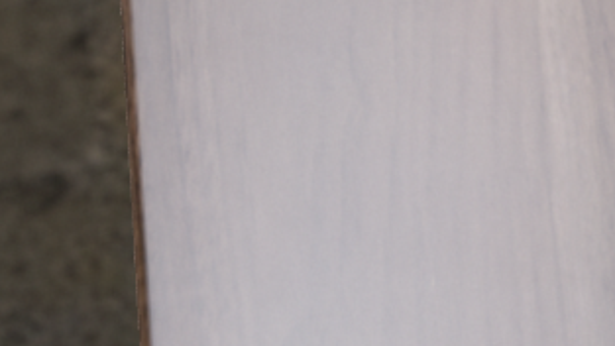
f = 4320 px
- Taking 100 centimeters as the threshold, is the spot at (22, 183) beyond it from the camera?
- yep
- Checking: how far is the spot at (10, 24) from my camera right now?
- roughly 215.7 centimeters
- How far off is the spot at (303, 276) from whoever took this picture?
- roughly 108.4 centimeters
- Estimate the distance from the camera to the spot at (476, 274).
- roughly 107.8 centimeters
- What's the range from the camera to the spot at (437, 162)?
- roughly 109.5 centimeters
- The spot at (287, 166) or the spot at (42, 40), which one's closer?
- the spot at (287, 166)
